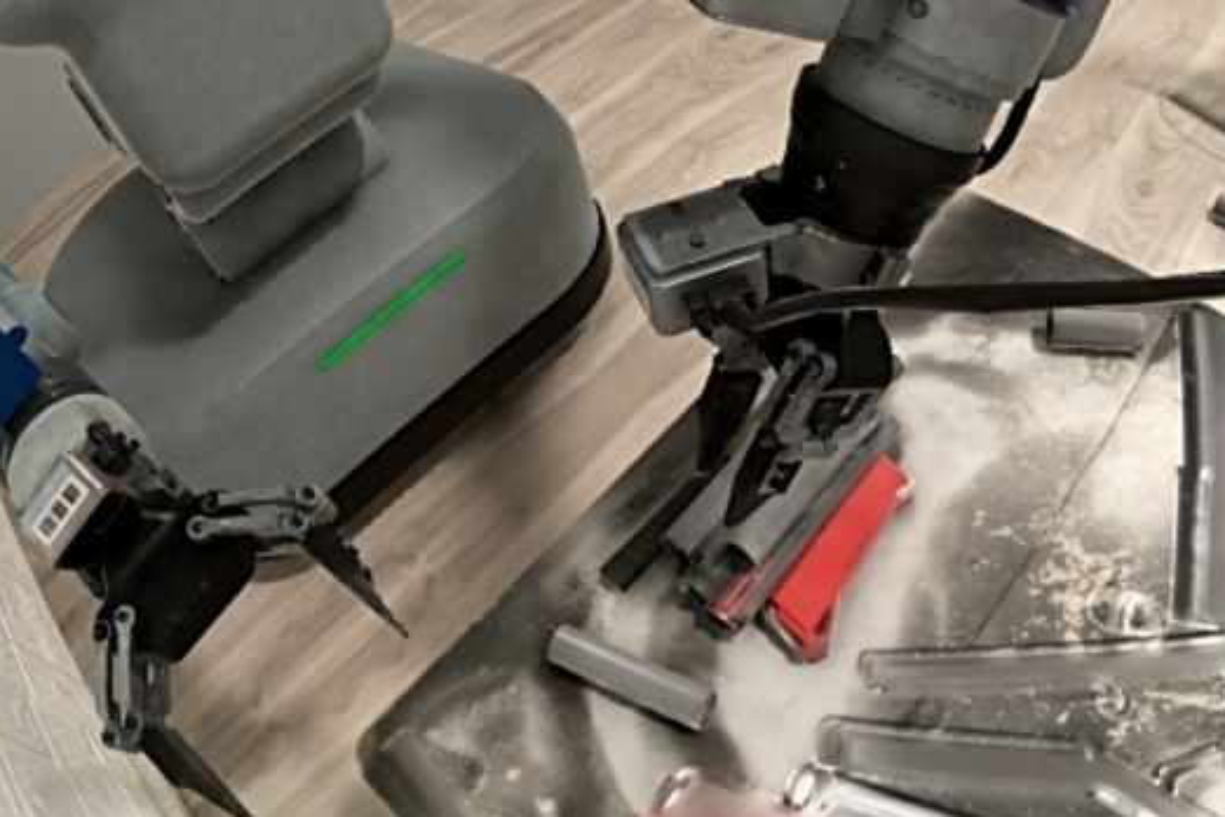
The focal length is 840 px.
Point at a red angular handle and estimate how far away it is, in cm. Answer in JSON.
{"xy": [803, 585], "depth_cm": 42.3}
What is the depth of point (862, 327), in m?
0.285
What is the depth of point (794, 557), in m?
0.437
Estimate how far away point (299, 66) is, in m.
0.494
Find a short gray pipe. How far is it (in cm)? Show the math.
Pixel: (597, 665)
Endpoints: (549, 638), (713, 713)
Apparent size = sqrt((713 - 549)**2 + (713 - 638)**2) = 180 px
Actual size ~ 9.3 cm
Depth = focal length * actual size / apparent size = 840 * 9.3 / 180 = 43.4 cm
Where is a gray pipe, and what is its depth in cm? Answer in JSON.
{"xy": [742, 592], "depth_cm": 42.6}
